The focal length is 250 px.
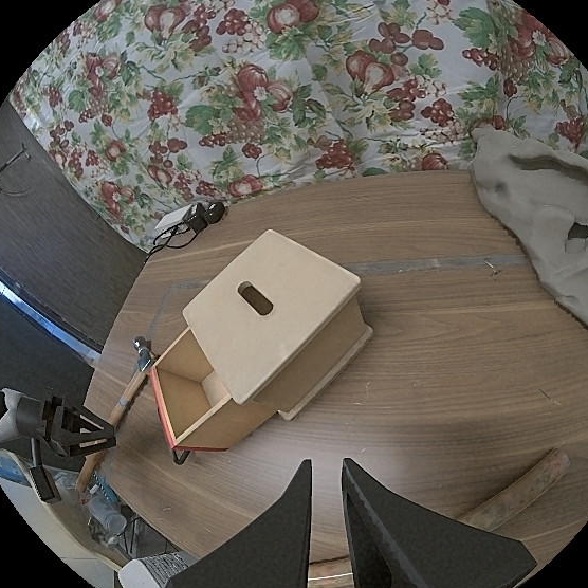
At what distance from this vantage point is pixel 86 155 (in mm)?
499

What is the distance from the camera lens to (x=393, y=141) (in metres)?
0.419

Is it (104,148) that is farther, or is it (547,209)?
(104,148)

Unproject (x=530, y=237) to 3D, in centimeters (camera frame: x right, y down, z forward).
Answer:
(32.1, -7.9, 22.2)

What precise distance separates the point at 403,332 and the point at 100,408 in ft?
2.044

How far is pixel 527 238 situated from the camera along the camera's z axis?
229 millimetres

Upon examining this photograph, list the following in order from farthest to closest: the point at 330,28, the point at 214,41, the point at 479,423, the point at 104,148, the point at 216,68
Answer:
1. the point at 104,148
2. the point at 216,68
3. the point at 214,41
4. the point at 330,28
5. the point at 479,423

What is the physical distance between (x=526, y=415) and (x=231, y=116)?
687 millimetres

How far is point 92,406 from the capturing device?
1.371ft

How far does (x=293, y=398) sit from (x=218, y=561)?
0.239 m

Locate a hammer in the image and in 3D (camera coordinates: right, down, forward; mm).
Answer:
[146,359], at (-270, 117, 388)

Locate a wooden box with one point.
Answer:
[293,309]

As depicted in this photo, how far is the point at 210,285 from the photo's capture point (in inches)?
11.06

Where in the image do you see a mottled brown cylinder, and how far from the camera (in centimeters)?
(494, 504), 11.0 centimeters

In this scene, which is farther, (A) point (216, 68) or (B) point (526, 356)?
(A) point (216, 68)

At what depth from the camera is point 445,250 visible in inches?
12.35

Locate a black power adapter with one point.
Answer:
(196, 213)

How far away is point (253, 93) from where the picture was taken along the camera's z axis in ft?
1.234

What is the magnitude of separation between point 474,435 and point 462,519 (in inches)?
3.57

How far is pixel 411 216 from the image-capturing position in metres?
0.375

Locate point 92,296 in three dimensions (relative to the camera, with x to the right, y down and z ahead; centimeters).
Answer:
(-143.6, 1.5, 136.4)
